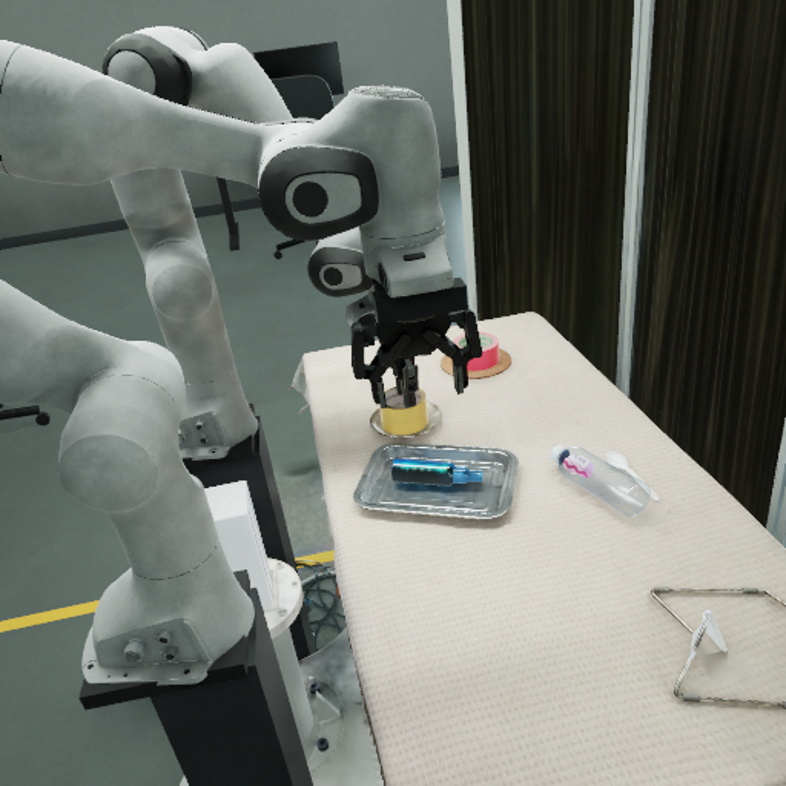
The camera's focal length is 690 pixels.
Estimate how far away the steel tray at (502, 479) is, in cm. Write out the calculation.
Real size ≈ 26.0 cm
Edge pixels: (362, 472), (513, 486)
Size in pixels = √((513 - 362)² + (486 - 472)²) = 152 px
Depth = focal length × real size / size in pixels = 690 × 26.0 / 152 = 118.0 cm
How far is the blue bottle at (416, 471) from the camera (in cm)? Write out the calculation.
Real size ≈ 10.4 cm
Edge pixels: (391, 470), (452, 474)
Size in pixels = √((452 - 391)² + (474 - 470)²) = 61 px
Depth = focal length × real size / size in pixels = 690 × 10.4 / 61 = 117.6 cm
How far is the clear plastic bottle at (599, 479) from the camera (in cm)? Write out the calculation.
Real size ≈ 15.4 cm
Edge pixels: (558, 456), (646, 505)
Size in pixels = √((646 - 558)² + (505 - 456)²) = 101 px
Depth = focal length × real size / size in pixels = 690 × 15.4 / 101 = 105.2 cm
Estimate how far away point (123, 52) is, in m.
0.92
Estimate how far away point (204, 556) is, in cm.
83.4
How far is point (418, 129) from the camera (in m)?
0.63
